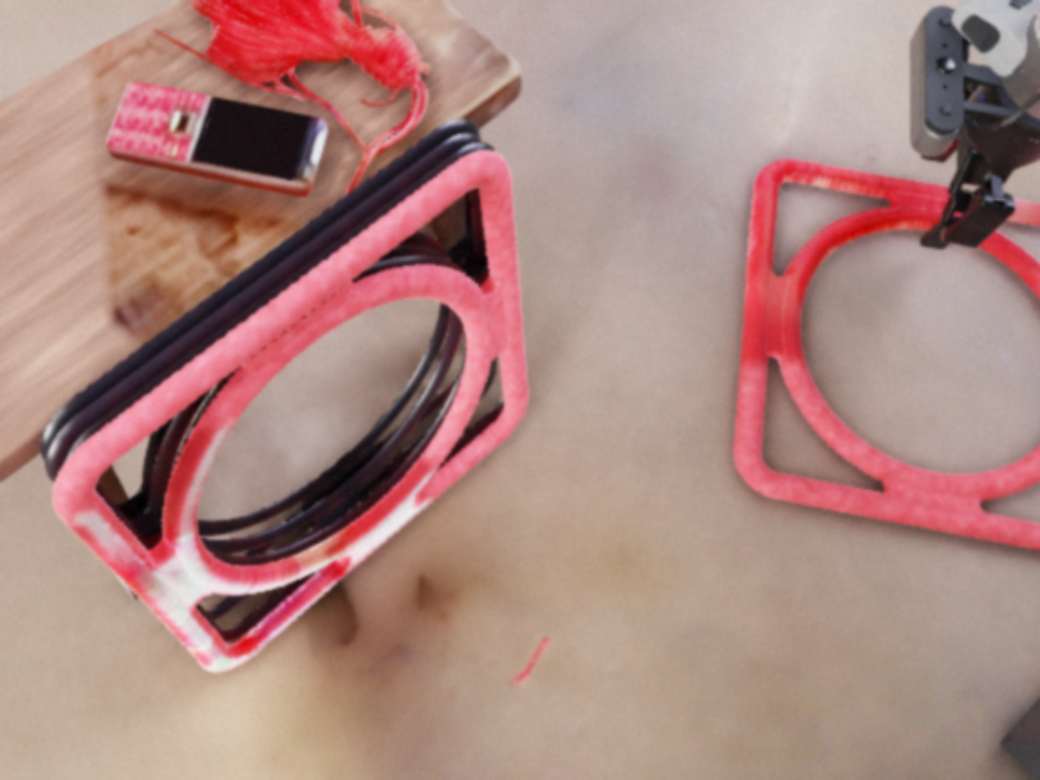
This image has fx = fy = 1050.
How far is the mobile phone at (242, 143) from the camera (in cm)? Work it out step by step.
True span ≈ 12.1 cm
Edges: (115, 118), (319, 159)
Span in the image = √((319 - 115)² + (159 - 118)²) = 208 px
Distance from the camera = focal length × true span / span in the image = 1050 × 12.1 / 208 = 61.1 cm
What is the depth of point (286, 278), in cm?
59.0
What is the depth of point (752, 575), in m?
0.85
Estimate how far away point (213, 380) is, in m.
0.57
